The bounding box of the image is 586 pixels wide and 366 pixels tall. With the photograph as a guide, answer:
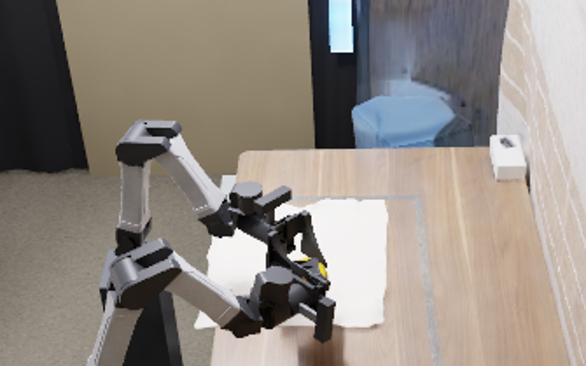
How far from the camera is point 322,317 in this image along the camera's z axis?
215.1 cm

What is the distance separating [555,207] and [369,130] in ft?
5.300

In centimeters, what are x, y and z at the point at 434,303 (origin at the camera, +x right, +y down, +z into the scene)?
(31.0, 26.5, 242.7)

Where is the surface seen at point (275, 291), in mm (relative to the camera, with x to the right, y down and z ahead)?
(-34, 210, 2111)

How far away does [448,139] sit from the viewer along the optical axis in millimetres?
3897

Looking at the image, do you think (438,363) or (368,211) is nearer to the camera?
(438,363)

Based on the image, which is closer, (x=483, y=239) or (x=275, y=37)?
(x=483, y=239)

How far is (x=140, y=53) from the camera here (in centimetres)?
405.2

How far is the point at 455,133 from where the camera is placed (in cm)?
389.9

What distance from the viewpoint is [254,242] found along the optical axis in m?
2.625

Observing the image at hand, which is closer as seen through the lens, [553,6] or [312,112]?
[553,6]

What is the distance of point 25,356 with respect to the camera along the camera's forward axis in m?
3.585

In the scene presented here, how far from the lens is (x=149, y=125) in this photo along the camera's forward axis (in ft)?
7.666

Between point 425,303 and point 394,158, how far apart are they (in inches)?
22.16

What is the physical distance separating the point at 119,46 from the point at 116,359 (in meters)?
2.175

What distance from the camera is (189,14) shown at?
395.2 cm

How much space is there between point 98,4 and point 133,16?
13.5cm

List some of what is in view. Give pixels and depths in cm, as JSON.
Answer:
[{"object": "white power outlet box", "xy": [504, 165], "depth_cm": 275.3}]
